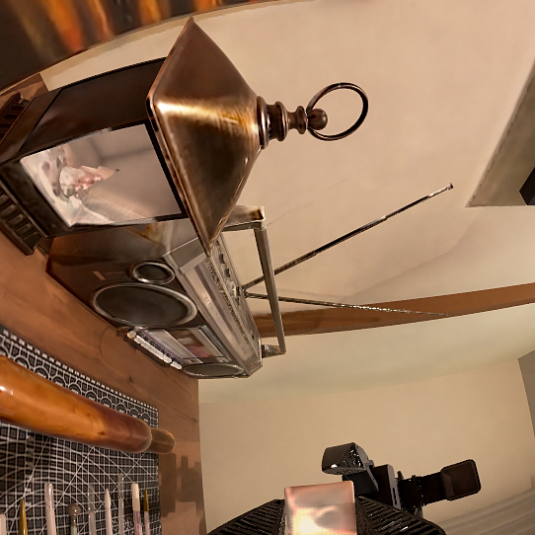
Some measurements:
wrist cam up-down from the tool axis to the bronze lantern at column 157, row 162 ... up: 20.4 cm
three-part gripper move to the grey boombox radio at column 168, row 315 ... left: 14.5 cm / up: 7.9 cm / forward: 19.1 cm
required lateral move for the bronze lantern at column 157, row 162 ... left
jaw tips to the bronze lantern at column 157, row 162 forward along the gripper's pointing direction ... 9.0 cm
